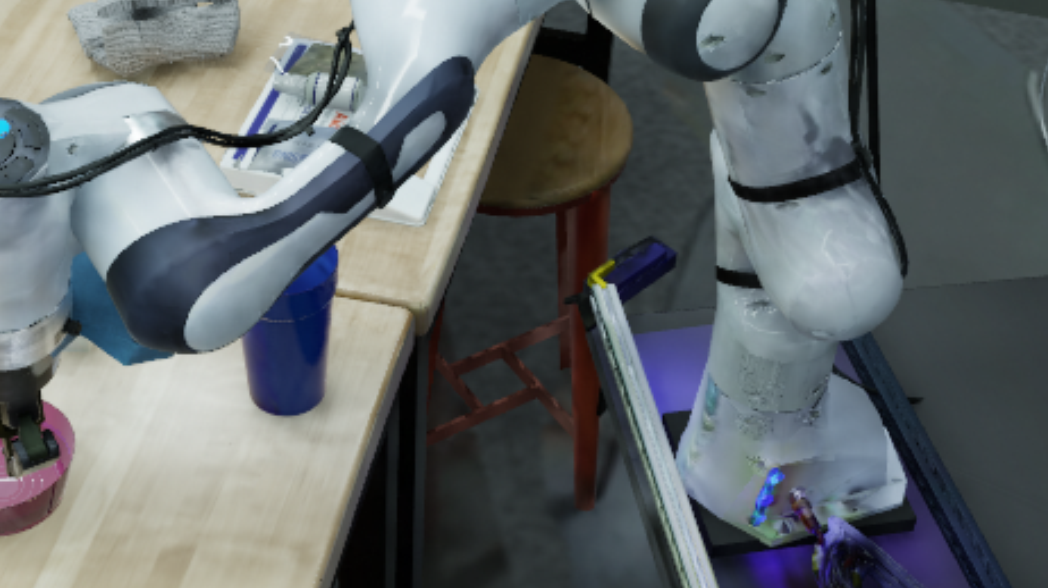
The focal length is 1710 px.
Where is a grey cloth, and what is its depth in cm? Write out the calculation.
Location: (125, 21)
Edges: (79, 37), (237, 6)
Span in the image = sqrt((237 - 79)**2 + (37 - 6)**2) = 161 px
Actual span ~ 17.1 cm
Distance = focal length * actual span / span in the image = 1710 * 17.1 / 161 = 181.6 cm
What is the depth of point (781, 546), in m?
1.602
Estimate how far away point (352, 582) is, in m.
1.701
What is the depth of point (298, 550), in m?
1.316
